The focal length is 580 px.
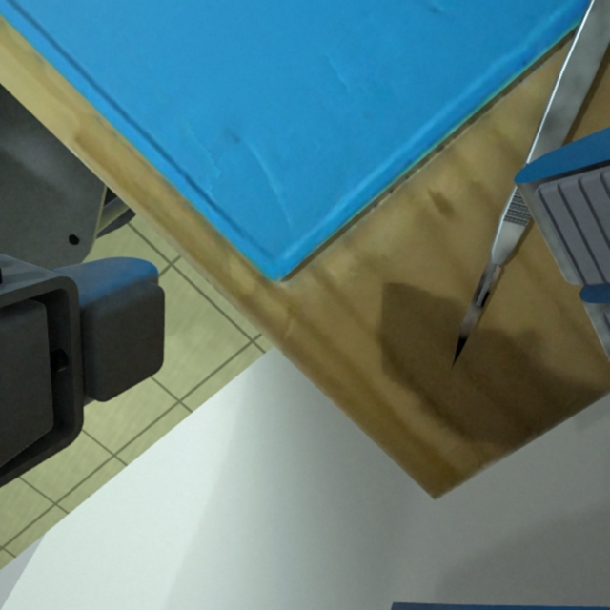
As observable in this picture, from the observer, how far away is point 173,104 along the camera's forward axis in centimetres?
18.0

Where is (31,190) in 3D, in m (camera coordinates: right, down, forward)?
(-0.287, -0.121, 0.608)

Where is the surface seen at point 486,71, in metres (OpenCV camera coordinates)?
(0.054, -0.069, 0.172)

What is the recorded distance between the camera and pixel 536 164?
4.24 inches

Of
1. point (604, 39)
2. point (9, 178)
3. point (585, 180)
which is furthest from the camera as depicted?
point (9, 178)

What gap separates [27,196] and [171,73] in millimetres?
504

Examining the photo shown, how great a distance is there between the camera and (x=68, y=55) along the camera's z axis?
17.6 centimetres

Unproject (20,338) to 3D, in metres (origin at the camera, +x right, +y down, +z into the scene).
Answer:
(-0.043, 0.005, 0.087)

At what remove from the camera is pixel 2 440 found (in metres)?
0.088

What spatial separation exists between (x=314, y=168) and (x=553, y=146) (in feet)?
0.243

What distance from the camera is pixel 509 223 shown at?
0.621 feet

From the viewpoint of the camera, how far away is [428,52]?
0.560 ft

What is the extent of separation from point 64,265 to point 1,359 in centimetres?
60.2

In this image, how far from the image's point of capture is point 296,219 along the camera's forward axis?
19.4 cm

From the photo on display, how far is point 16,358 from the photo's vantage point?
8.7 cm

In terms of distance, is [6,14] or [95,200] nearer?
[6,14]

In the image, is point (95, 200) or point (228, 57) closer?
point (228, 57)

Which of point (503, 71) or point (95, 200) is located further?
point (95, 200)

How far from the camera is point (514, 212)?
0.188 metres

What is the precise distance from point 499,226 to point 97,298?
0.137 m

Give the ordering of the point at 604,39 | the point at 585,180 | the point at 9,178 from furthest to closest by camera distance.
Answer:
the point at 9,178 → the point at 604,39 → the point at 585,180

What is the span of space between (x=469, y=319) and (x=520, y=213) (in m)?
0.041

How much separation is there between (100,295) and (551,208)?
0.079 meters
